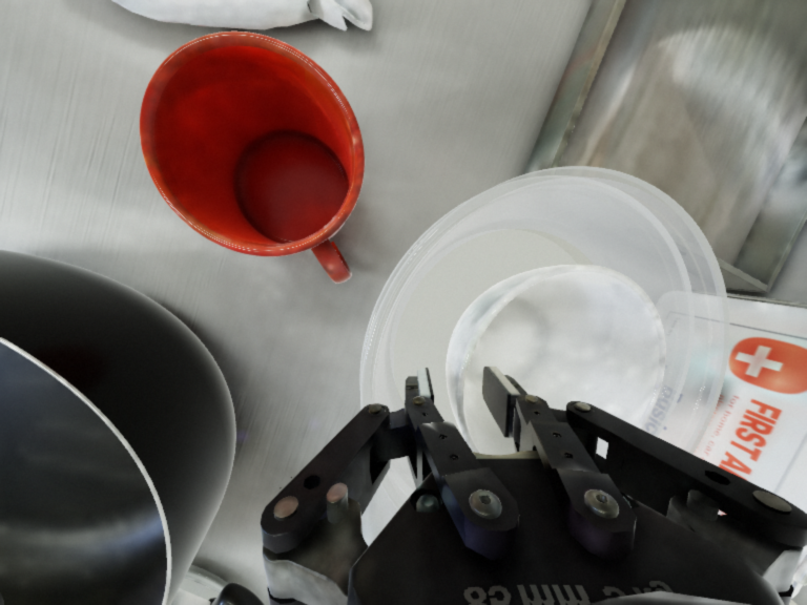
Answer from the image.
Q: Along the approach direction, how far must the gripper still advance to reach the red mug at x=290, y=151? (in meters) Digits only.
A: 0.054
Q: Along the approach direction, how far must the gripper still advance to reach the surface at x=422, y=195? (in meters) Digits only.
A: 0.075
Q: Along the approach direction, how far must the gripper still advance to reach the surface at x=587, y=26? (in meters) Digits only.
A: 0.089
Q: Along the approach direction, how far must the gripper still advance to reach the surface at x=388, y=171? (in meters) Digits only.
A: 0.070
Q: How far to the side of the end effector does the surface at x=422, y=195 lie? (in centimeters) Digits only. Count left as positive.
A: 1.6
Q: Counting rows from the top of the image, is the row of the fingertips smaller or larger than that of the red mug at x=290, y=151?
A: larger
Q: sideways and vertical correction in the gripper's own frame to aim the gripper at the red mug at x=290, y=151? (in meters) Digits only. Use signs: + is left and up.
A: [0.110, 0.144]
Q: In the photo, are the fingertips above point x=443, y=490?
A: yes
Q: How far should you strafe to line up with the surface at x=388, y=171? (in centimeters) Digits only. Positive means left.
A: 4.3
